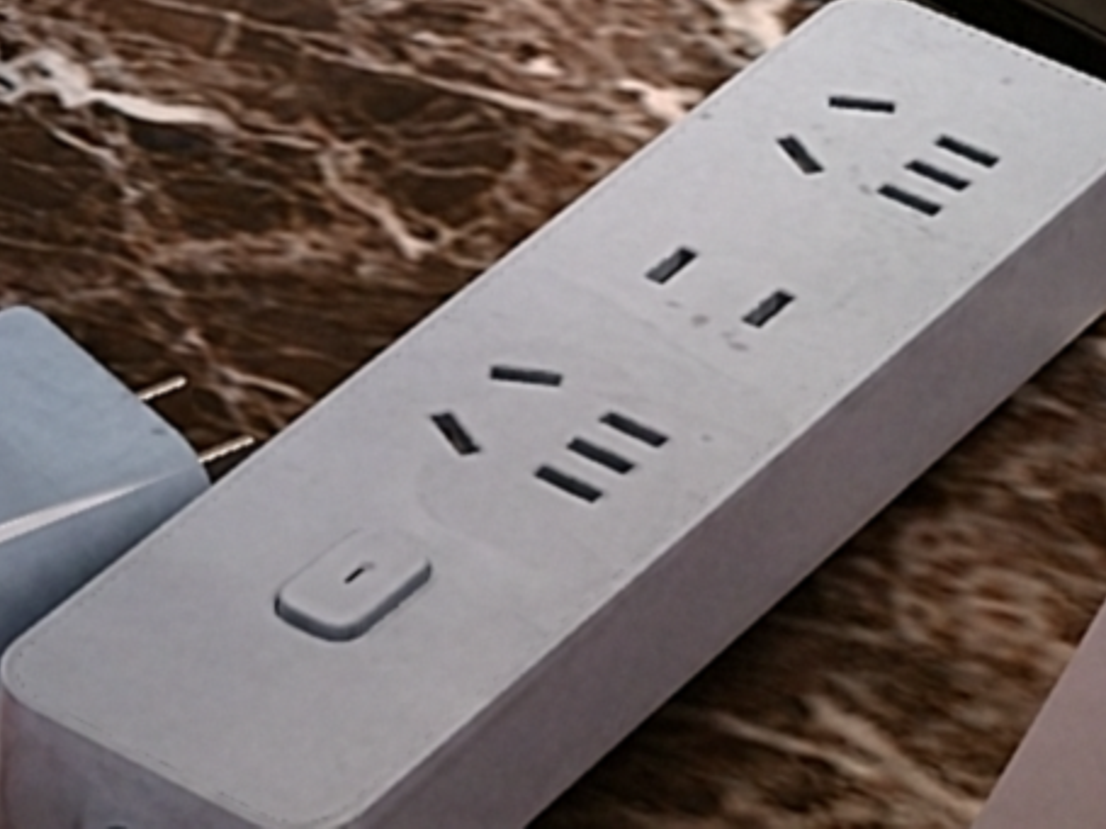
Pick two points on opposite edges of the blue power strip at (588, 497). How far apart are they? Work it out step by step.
Actual size ≈ 4.9 cm
Endpoints: (440, 308), (714, 658)
Apparent size = √((714 − 440)² + (658 − 308)²) = 444 px
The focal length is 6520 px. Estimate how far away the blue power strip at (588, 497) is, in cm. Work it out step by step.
Distance = focal length × actual size / apparent size = 6520 × 4.9 / 444 = 72.0 cm
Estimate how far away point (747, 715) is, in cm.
70.8
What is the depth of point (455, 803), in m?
0.666
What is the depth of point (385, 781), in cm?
65.3
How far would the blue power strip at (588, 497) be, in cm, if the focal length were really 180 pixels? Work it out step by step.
Distance = focal length × actual size / apparent size = 180 × 4.9 / 444 = 2.0 cm
